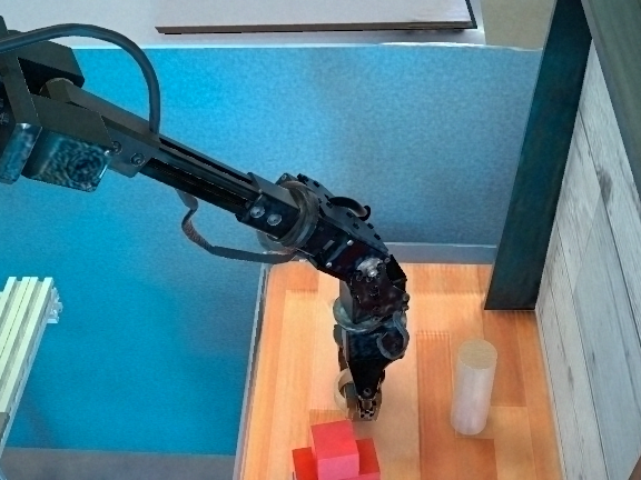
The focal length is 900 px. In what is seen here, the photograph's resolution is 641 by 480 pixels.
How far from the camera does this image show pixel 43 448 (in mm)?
1359

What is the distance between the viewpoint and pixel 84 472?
52.28 inches

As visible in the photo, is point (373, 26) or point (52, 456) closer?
point (373, 26)

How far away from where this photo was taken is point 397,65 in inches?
32.24

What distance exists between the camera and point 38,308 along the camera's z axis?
0.763 metres

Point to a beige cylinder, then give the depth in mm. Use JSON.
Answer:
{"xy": [477, 360], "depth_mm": 676}

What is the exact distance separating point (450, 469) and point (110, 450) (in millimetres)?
778

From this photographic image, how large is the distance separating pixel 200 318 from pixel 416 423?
402 millimetres

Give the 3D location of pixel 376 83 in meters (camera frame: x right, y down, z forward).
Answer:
(0.052, -0.144, 0.830)

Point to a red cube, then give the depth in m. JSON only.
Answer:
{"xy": [333, 442], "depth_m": 0.629}

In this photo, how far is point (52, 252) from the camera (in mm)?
985

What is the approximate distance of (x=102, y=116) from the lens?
0.468 meters

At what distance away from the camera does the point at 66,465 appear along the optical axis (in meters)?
1.338

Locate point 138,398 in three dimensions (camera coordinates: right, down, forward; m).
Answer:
(-0.255, 0.222, 1.249)

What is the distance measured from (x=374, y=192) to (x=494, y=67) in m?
0.172

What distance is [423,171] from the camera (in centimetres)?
88.1

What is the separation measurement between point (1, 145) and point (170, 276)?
1.956 ft

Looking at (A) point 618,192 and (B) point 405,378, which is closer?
(A) point 618,192

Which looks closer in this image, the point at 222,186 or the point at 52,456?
the point at 222,186
